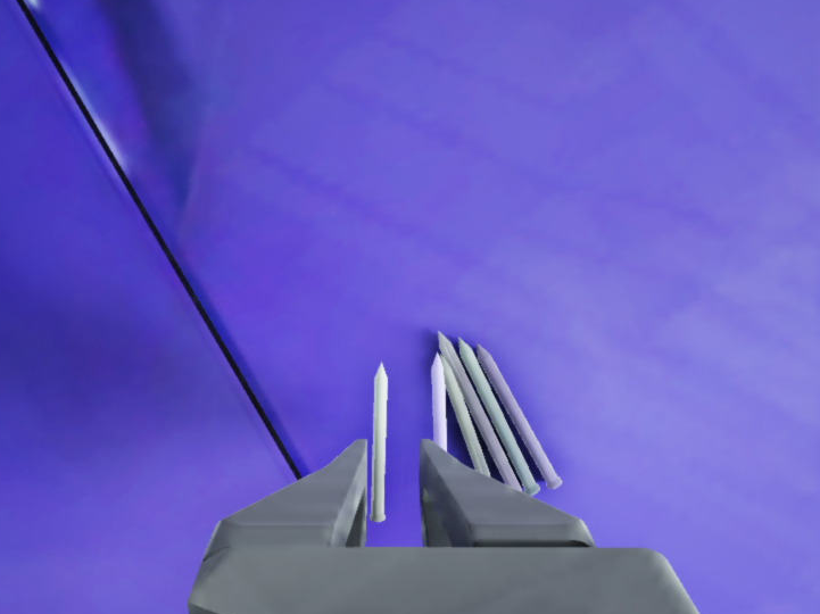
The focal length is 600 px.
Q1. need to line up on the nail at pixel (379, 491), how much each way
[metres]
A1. left: 0.004 meters and down: 0.018 meters

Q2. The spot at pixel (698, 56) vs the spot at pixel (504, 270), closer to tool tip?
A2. the spot at pixel (504, 270)

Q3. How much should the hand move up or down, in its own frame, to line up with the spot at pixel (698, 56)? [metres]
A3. up: 0.105 meters

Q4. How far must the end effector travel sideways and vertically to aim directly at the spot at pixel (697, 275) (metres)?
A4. right: 0.091 meters and up: 0.045 meters

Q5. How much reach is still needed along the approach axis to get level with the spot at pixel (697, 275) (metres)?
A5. approx. 0.030 meters

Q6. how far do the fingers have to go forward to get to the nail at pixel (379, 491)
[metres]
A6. approx. 0.009 meters

